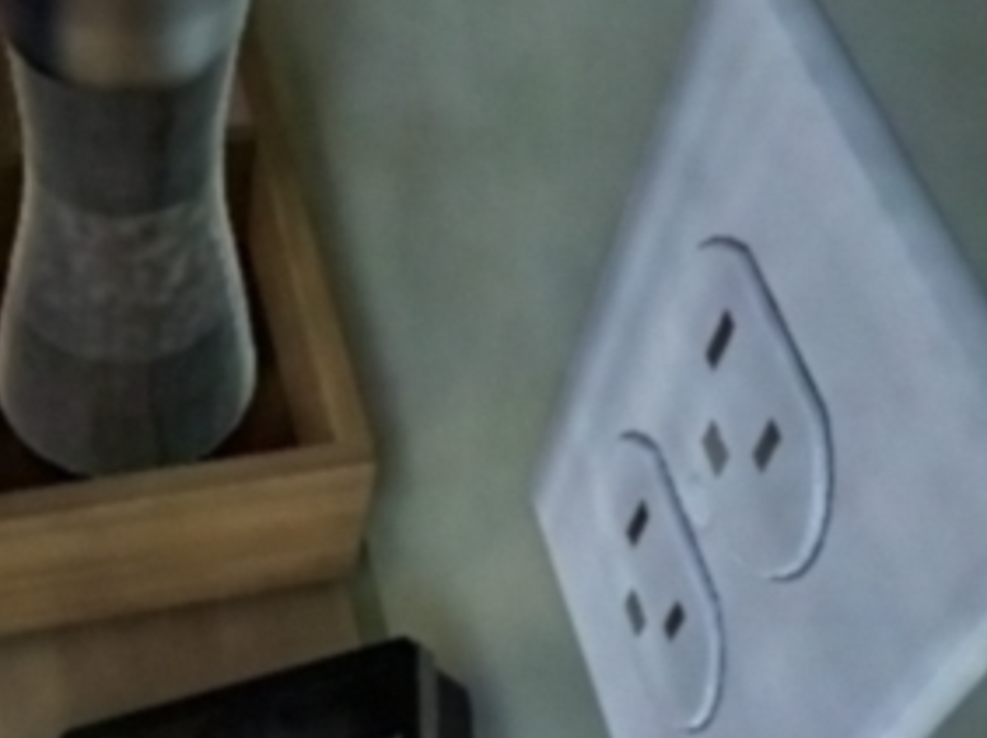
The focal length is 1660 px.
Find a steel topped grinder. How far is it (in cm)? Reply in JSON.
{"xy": [138, 355], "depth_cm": 36.8}
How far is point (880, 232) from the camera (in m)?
0.143
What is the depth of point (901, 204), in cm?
14.3
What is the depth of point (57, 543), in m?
0.351
